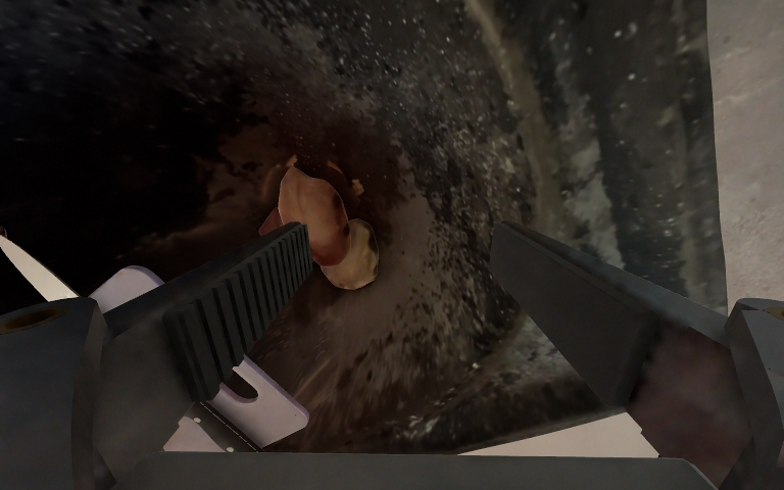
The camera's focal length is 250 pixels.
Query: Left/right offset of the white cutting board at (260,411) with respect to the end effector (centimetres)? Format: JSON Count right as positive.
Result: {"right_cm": -12.8}
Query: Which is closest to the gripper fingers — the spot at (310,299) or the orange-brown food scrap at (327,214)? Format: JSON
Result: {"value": "orange-brown food scrap at (327,214)"}
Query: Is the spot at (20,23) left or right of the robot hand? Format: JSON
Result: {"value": "left"}
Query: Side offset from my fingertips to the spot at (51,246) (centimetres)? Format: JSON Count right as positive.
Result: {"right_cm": -32.7}
